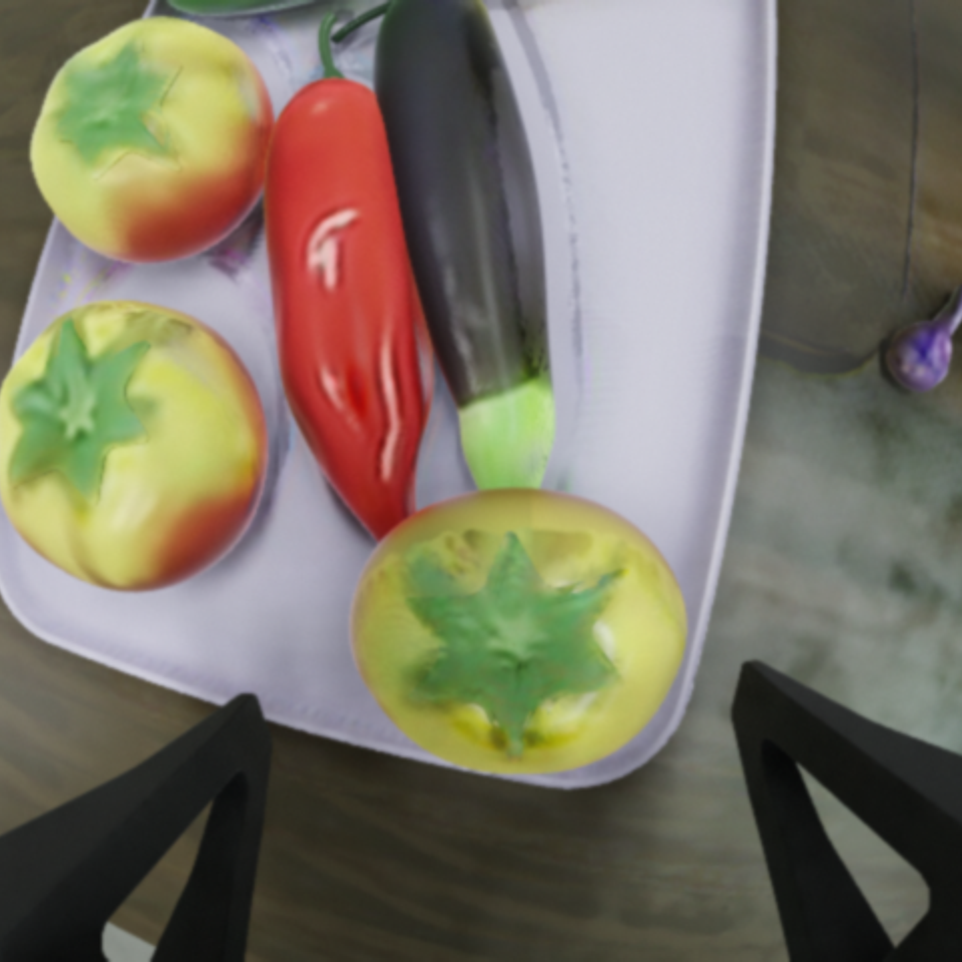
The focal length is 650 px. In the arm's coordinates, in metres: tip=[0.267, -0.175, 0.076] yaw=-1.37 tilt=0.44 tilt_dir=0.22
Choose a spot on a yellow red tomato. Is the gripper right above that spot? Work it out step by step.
Yellow red tomato: at (592, 612)
Where the gripper would land: (498, 703)
Gap right in the image ≈ 0.019 m
Gap up in the image ≈ 0.017 m
Image right, in the arm's axes = (cos(yaw), sin(yaw)) = (cos(-1.37), sin(-1.37)) = (0.199, -0.980)
Image up, in the arm's axes = (-sin(yaw), cos(yaw)) = (0.980, 0.199)
Move = gap right · image right + gap up · image up = 0.019 · (0.199, -0.980) + 0.017 · (0.980, 0.199) = (0.020, -0.015) m
Target = tip + move = (0.267, -0.175) + (0.020, -0.015) = (0.287, -0.190) m
Distance to move = √(0.020² + (-0.015)²) = 0.025 m
Lined up (within 0.02 m)? 0.025 ≥ 0.02, so no
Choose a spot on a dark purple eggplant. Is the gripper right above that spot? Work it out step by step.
Dark purple eggplant: at (498, 215)
Where the gripper would land: (498, 703)
Gap right in the image ≈ 0.005 m
Gap up in the image ≈ 0.105 m
Image right, in the arm's axes = (cos(yaw), sin(yaw)) = (cos(-1.37), sin(-1.37)) = (0.199, -0.980)
Image up, in the arm's axes = (-sin(yaw), cos(yaw)) = (0.980, 0.199)
Move = gap right · image right + gap up · image up = 0.005 · (0.199, -0.980) + 0.105 · (0.980, 0.199) = (0.104, 0.016) m
Target = tip + move = (0.267, -0.175) + (0.104, 0.016) = (0.371, -0.159) m
Distance to move = √(0.104² + 0.016²) = 0.105 m
Lined up (within 0.02 m)? 0.105 ≥ 0.02, so no
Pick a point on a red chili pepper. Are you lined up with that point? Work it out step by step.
Red chili pepper: at (377, 391)
Where the gripper would land: (498, 703)
Gap right in the image ≈ -0.024 m
Gap up in the image ≈ 0.064 m
Image right, in the arm's axes = (cos(yaw), sin(yaw)) = (cos(-1.37), sin(-1.37)) = (0.199, -0.980)
Image up, in the arm's axes = (-sin(yaw), cos(yaw)) = (0.980, 0.199)
Move = gap right · image right + gap up · image up = -0.024 · (0.199, -0.980) + 0.064 · (0.980, 0.199) = (0.058, 0.036) m
Target = tip + move = (0.267, -0.175) + (0.058, 0.036) = (0.325, -0.139) m
Distance to move = √(0.058² + 0.036²) = 0.068 m
Lined up (within 0.02 m)? 0.068 ≥ 0.02, so no
